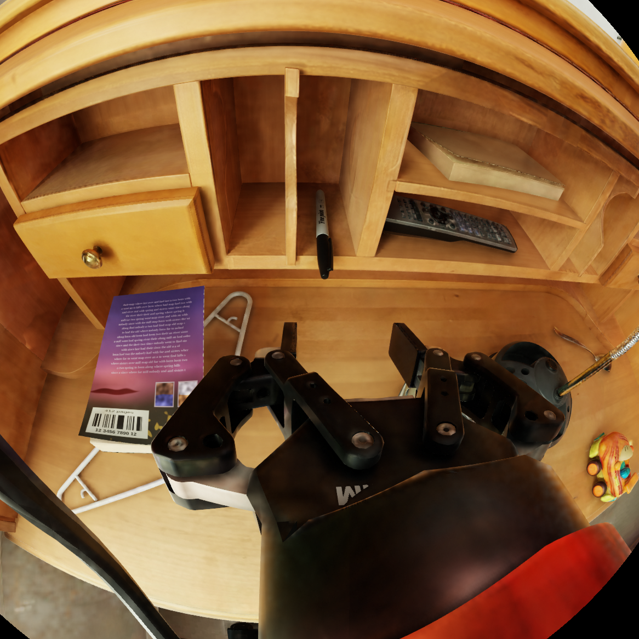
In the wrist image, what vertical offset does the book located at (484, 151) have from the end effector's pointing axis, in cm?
14.7 cm up
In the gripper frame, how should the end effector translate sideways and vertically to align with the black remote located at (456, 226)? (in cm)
15.0 cm right, 6.3 cm up
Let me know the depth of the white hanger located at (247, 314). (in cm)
roughly 41.0 cm
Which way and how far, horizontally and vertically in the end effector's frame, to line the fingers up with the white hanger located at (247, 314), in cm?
8.9 cm left, 7.5 cm down
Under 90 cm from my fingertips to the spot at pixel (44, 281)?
yes
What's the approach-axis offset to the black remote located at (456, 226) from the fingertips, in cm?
roughly 13.0 cm
